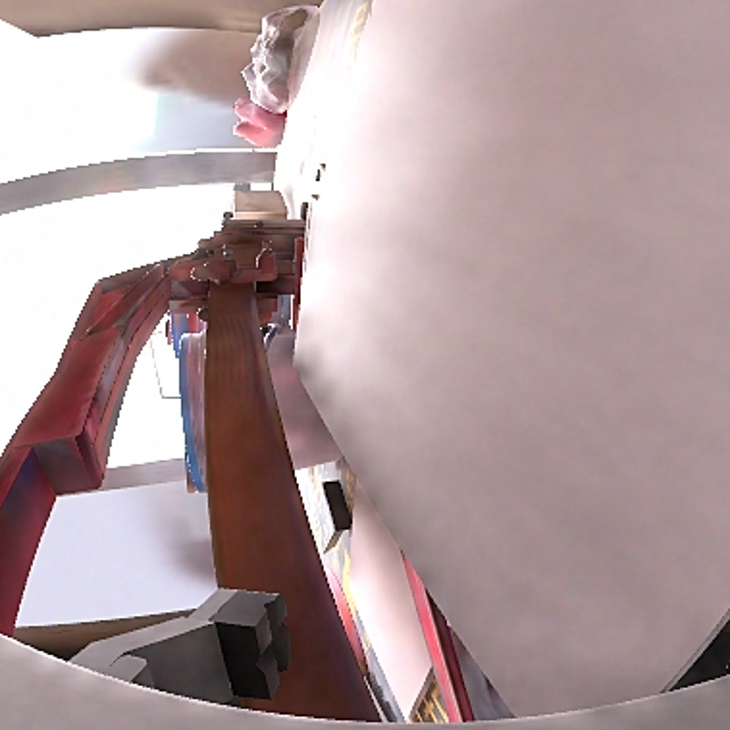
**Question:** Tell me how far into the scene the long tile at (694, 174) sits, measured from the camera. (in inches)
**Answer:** 1.5 in

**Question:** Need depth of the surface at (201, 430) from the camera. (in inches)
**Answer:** 18.1 in

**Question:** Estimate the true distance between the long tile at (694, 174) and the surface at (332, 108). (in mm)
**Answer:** 620 mm

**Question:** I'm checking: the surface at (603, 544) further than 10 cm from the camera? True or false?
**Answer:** false

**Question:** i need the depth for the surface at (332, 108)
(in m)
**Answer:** 0.546 m

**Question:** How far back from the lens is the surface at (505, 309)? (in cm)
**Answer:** 7.4 cm

